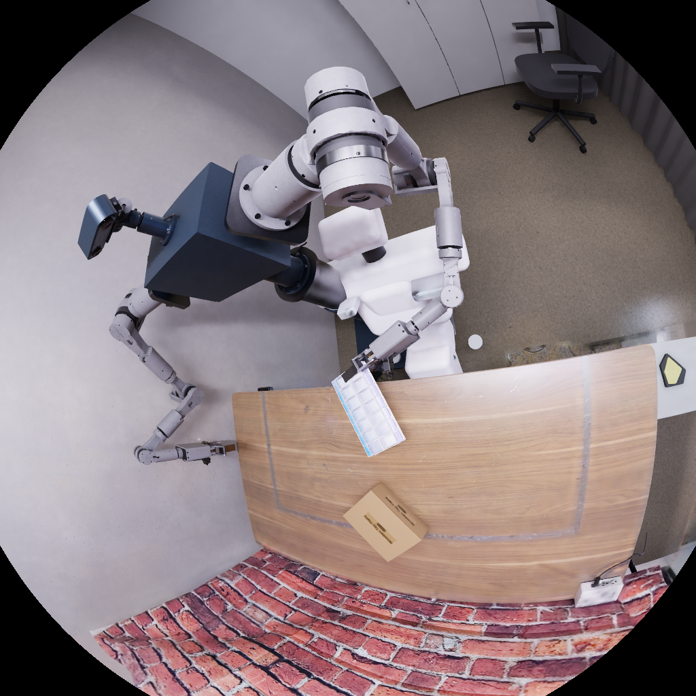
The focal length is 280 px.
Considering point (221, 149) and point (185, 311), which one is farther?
point (221, 149)

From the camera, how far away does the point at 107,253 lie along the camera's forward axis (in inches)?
28.36

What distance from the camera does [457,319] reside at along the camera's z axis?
1.475 metres

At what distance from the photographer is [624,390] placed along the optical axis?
0.410 meters

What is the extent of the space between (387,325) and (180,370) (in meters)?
0.821

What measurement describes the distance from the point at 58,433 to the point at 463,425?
1227 mm

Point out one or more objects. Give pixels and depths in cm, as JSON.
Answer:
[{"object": "brown cardboard box", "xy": [388, 521], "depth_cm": 64.3}]

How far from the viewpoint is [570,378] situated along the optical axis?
1.622 feet

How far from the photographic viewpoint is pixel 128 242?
795 mm

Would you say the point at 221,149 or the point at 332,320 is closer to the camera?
the point at 221,149

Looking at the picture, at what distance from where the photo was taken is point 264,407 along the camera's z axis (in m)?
1.012

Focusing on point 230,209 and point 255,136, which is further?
point 255,136

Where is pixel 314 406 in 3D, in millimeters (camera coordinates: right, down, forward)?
(-110, 189, 881)

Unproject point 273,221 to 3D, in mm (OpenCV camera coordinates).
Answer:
(-116, -196, 387)

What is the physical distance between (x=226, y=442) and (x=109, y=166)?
4.412ft

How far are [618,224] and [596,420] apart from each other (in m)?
1.398

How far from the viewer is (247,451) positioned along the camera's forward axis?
1.065m

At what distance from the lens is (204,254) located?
420mm
